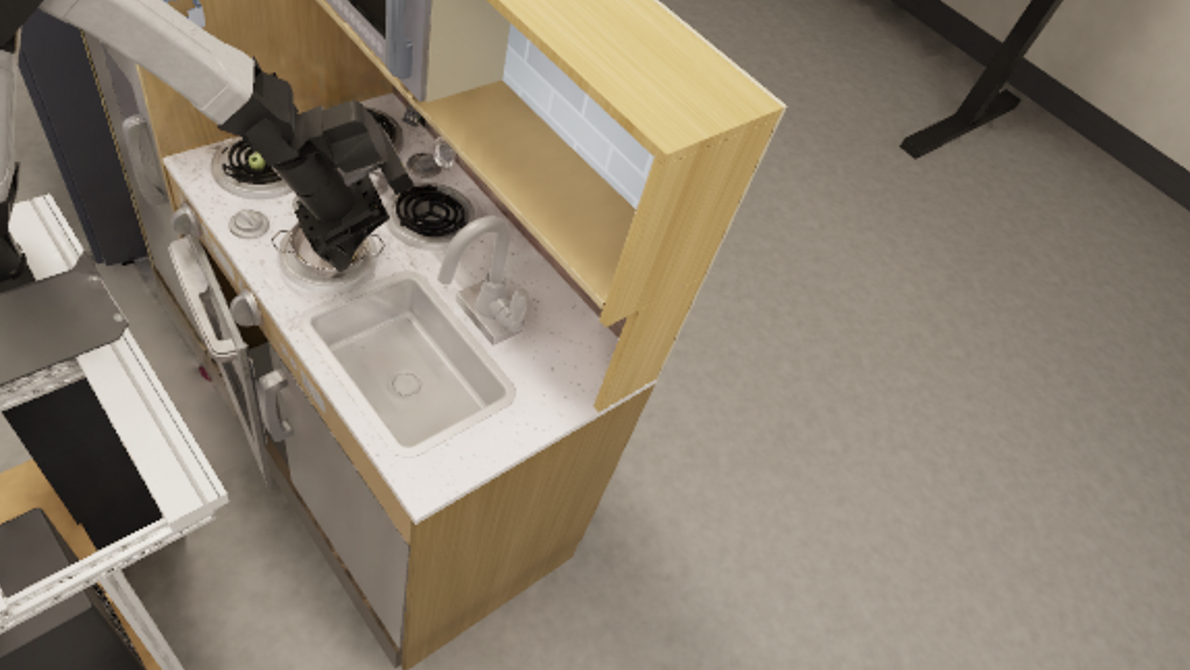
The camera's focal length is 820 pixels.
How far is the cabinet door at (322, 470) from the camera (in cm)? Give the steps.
Physical size ≈ 38.0 cm
Opposite edges: (261, 375), (406, 600)
Size in the image = sqrt((406 - 261)^2 + (600 - 375)^2) = 268 px
Depth = focal length * physical size / size in the image = 820 * 38.0 / 268 = 116.3 cm
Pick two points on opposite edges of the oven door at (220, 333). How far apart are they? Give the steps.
Physical size ≈ 35.1 cm
Opposite edges: (179, 238), (267, 439)
Size in the image = sqrt((267 - 179)^2 + (439 - 238)^2) = 219 px
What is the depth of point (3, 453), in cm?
151.8
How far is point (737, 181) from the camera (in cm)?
82.4
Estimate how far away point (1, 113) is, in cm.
78.4
